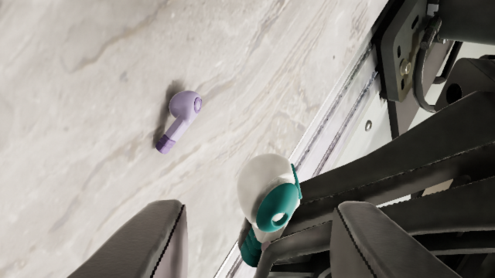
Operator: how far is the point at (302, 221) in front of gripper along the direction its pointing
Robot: 29 mm
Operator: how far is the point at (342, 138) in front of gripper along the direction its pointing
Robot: 299 mm
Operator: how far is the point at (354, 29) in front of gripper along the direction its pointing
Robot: 312 mm
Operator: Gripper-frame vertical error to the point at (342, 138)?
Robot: Down 160 mm
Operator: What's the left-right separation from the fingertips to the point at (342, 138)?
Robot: Right 71 mm
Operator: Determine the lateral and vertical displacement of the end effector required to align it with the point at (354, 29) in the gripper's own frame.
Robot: Right 75 mm, down 76 mm
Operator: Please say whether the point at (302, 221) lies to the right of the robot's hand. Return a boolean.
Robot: True
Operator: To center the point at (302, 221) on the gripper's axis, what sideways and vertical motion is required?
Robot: Right 10 mm, down 22 mm
